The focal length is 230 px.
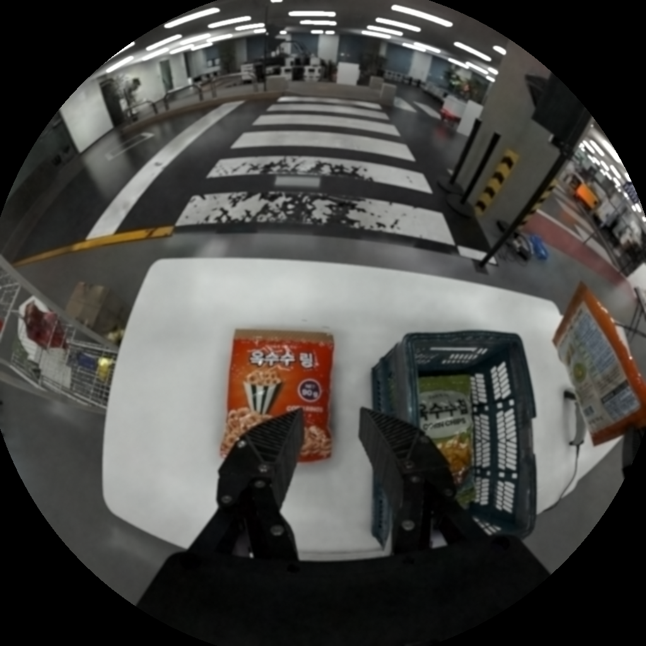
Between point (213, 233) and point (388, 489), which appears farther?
point (213, 233)

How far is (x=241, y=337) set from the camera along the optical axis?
35.7cm

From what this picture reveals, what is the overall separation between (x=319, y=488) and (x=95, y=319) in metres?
1.375

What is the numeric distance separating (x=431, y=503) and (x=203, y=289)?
1.611ft

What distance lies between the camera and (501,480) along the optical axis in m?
0.227

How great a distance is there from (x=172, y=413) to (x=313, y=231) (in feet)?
4.737

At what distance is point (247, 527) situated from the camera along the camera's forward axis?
5.4 centimetres

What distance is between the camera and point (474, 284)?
48.9 cm

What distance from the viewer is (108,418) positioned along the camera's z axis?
0.306 m

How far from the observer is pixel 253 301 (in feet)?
1.420

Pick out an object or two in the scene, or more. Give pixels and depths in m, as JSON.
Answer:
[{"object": "dark blue crate", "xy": [407, 369], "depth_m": 0.224}, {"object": "white wire rack", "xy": [59, 311], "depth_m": 0.378}, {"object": "orange snack bag", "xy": [583, 358], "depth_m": 0.181}]

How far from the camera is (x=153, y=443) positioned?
30.4cm

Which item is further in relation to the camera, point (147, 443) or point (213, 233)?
point (213, 233)

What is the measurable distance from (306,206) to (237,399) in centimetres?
167.3

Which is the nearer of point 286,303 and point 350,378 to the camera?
point 350,378

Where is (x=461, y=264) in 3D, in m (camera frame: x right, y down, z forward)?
(1.048, -0.442, 1.522)

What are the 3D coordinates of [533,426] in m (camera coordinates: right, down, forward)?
(0.484, 0.237, 0.346)

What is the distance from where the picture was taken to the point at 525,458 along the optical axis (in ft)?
0.641
